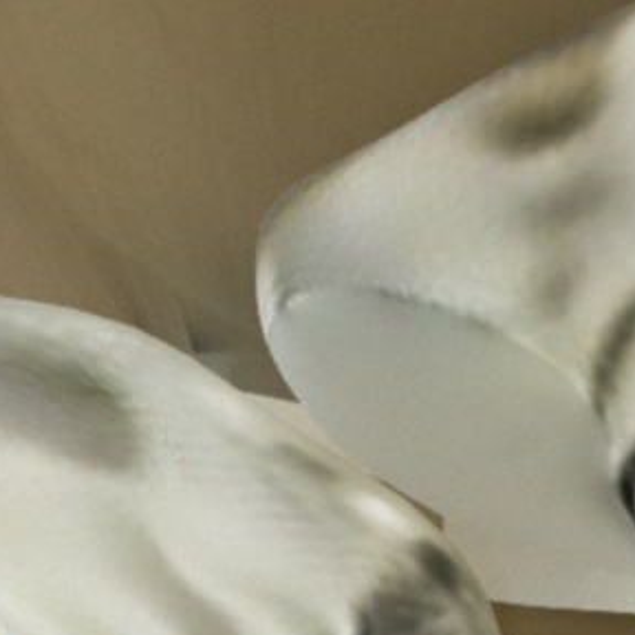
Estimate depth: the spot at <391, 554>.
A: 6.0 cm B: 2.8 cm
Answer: A
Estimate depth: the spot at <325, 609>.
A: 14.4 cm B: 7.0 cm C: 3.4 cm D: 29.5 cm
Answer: B
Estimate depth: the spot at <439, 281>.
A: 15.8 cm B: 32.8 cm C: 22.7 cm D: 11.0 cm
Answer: D
